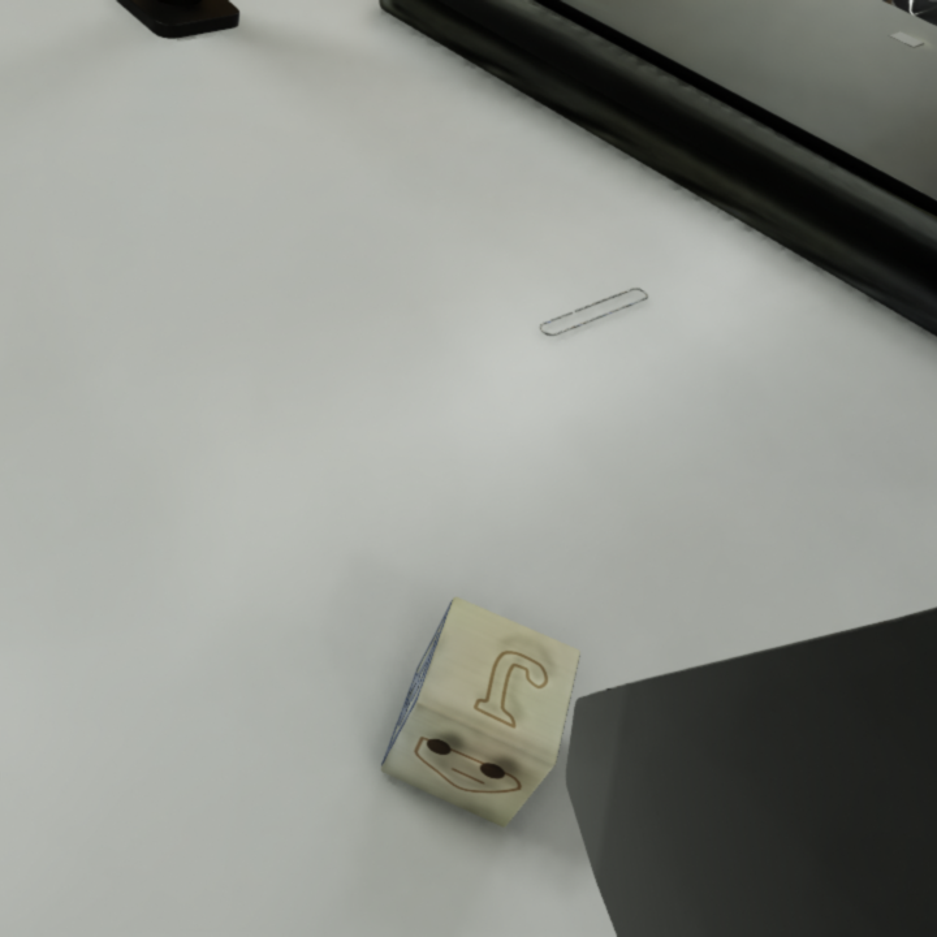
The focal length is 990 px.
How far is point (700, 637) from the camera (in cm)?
25.8
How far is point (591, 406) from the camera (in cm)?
31.5
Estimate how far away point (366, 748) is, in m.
0.216
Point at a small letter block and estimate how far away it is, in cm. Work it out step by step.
Location: (473, 755)
Edges: (449, 801), (525, 626)
Span in the image = √((525 − 449)² + (801 − 626)²) = 191 px
Actual span ≈ 4.0 cm
Depth = focal length × actual span / span in the image = 990 × 4.0 / 191 = 20.7 cm
